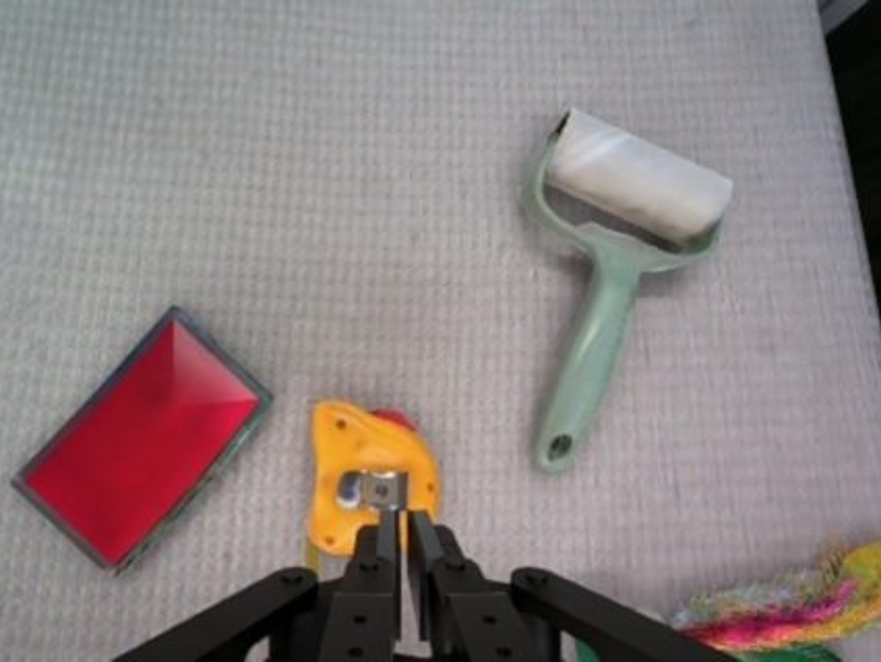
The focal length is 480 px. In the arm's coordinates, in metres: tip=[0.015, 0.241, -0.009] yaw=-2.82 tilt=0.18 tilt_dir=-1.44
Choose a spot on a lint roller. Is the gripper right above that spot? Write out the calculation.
Lint roller: at (660, 201)
Going straight down, the gripper lands at: (389, 505)
Error right in the picture ≈ 0.152 m
Error up in the picture ≈ 0.158 m
Picture right, in the arm's axes = (cos(yaw), sin(yaw)) = (cos(-2.82), sin(-2.82)) = (-0.949, -0.316)
Picture up, in the arm's axes = (-sin(yaw), cos(yaw)) = (0.316, -0.949)
Move = error right · picture right + error up · picture up = 0.152 · (-0.949, -0.316) + 0.158 · (0.316, -0.949) = (-0.094, -0.198) m
Goal = tip + move = (0.015, 0.241) + (-0.094, -0.198) = (-0.079, 0.043) m
Distance to move = √((-0.094)² + (-0.198)²) = 0.219 m
Lined up (within 0.02 m)? 0.219 ≥ 0.02, so no
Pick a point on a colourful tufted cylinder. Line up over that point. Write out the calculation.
Colourful tufted cylinder: at (766, 636)
Going straight down, the gripper lands at: (389, 505)
Error right in the picture ≈ 0.188 m
Error up in the picture ≈ -0.067 m
Picture right, in the arm's axes = (cos(yaw), sin(yaw)) = (cos(-2.82), sin(-2.82)) = (-0.949, -0.316)
Picture up, in the arm's axes = (-sin(yaw), cos(yaw)) = (0.316, -0.949)
Move = error right · picture right + error up · picture up = 0.188 · (-0.949, -0.316) + (-0.067) · (0.316, -0.949) = (-0.200, 0.004) m
Goal = tip + move = (0.015, 0.241) + (-0.200, 0.004) = (-0.185, 0.245) m
Distance to move = √((-0.200)² + 0.004²) = 0.200 m
Lined up already (within 0.02 m)? 0.200 ≥ 0.02, so no
